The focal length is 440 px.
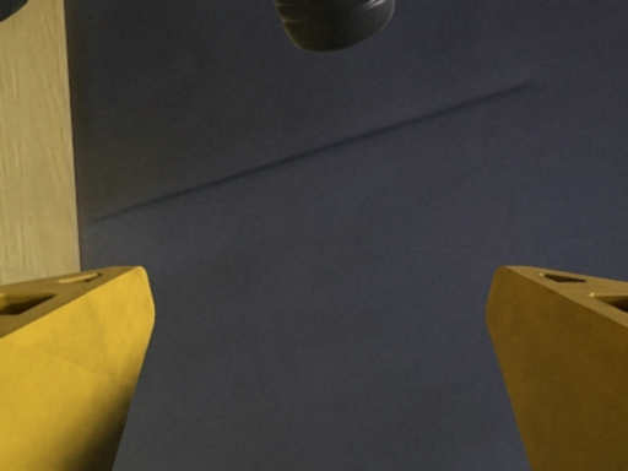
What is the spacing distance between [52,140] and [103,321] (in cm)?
35.7

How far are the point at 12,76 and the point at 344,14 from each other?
34.7cm

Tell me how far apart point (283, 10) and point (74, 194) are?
1.083 feet

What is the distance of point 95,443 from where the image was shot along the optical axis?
0.073 m

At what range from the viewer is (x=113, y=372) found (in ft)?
0.259

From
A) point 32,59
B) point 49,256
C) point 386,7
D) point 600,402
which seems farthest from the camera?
point 32,59

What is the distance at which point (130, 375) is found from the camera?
0.281ft

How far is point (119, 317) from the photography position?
0.081m

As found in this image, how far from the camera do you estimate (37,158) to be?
1.147 ft

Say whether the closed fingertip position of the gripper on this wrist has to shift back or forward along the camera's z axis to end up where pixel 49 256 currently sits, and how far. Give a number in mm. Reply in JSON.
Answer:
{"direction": "forward", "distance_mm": 245}

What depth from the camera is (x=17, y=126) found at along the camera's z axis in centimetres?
33.9

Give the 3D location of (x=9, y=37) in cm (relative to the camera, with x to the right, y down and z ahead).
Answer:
(-24.1, -15.7, 35.1)

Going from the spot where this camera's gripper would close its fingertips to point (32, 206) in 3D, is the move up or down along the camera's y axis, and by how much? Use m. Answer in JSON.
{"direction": "up", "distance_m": 0.033}

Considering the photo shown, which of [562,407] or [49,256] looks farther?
[49,256]

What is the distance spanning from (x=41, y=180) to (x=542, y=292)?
37.6cm

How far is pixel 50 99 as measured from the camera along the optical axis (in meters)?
0.377

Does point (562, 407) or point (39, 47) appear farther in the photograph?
point (39, 47)

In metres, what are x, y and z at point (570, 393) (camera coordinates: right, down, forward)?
(0.039, 0.024, 0.067)

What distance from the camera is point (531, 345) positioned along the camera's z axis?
7.8 cm

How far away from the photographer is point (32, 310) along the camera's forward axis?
6.1 cm

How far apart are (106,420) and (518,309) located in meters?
0.076

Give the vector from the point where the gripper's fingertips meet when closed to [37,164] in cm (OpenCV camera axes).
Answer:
(-21.8, -6.7, 25.4)

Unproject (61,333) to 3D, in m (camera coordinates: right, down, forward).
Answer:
(-0.036, 0.014, 0.063)

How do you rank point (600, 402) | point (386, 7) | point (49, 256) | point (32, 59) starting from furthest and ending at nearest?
point (32, 59) → point (49, 256) → point (386, 7) → point (600, 402)

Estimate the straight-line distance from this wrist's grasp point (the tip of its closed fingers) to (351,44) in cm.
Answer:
6.4

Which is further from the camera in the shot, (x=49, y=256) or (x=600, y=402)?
(x=49, y=256)
